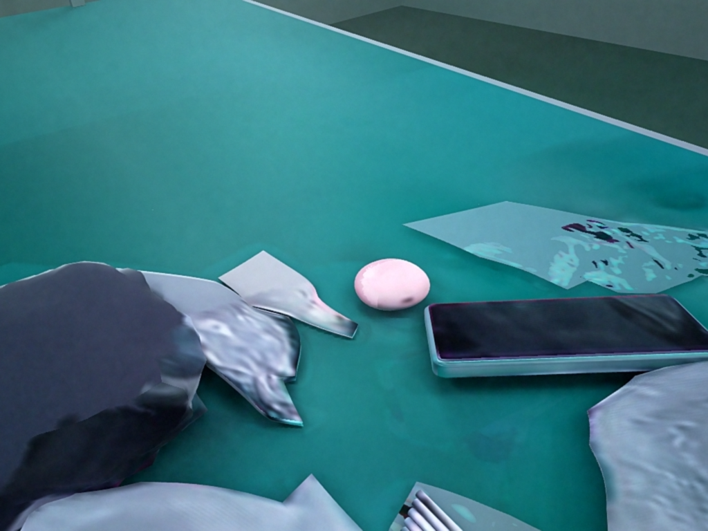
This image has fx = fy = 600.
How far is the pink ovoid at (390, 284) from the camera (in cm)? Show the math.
Real size ≈ 5.2 cm
Endpoints: (354, 284), (429, 284)
Apparent size = 429 - 354 = 75 px
Distance = focal length · real size / apparent size = 600 · 5.2 / 75 = 41.6 cm
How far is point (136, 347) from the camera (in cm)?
34.5
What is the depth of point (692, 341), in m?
0.340
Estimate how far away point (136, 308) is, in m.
0.372
